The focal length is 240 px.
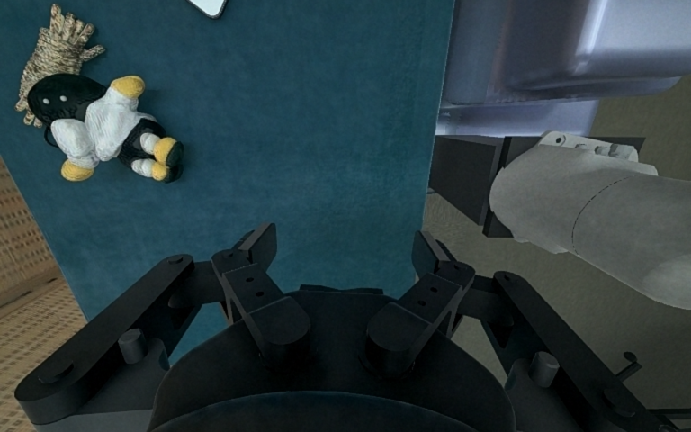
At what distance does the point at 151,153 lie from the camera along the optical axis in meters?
0.35

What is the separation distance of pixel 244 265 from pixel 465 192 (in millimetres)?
485

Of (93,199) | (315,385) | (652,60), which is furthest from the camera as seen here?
(93,199)

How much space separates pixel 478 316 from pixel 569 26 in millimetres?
446

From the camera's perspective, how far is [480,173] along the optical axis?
1.413ft

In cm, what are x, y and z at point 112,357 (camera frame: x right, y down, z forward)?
(-5.9, 3.6, 6.1)

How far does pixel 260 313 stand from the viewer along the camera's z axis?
0.207 feet

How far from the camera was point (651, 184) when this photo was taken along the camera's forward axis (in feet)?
0.75

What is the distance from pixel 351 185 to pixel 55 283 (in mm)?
968

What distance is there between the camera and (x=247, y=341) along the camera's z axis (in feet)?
0.21

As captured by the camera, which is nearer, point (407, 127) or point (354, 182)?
point (407, 127)

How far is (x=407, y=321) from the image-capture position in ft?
0.21

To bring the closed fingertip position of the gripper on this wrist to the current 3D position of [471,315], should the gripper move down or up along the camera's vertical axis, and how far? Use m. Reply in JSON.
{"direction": "down", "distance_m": 0.029}

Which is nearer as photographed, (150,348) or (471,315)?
(150,348)

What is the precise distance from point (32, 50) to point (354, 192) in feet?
1.64

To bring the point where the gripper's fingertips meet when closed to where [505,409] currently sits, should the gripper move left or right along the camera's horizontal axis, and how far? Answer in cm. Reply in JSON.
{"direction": "right", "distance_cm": 3.5}

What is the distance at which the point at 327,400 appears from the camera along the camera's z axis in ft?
0.09

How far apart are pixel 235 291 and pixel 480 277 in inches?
3.89

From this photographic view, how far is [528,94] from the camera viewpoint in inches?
17.88

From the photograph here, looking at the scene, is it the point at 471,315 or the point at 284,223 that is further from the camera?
the point at 284,223

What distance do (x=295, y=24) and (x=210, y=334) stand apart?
1.997ft

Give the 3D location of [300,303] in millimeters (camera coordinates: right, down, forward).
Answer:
(-15, 29, 79)

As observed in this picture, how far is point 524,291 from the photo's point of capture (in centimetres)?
9.0

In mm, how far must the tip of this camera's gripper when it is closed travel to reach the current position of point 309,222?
287

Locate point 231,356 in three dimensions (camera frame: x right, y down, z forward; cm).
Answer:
(-2.9, 3.5, 6.0)

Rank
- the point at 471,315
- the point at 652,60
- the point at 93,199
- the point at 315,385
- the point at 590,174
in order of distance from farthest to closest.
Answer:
the point at 93,199 → the point at 652,60 → the point at 590,174 → the point at 471,315 → the point at 315,385

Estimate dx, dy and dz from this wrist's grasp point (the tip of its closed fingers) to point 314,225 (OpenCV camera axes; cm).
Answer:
(-5.6, 0.4, 28.1)
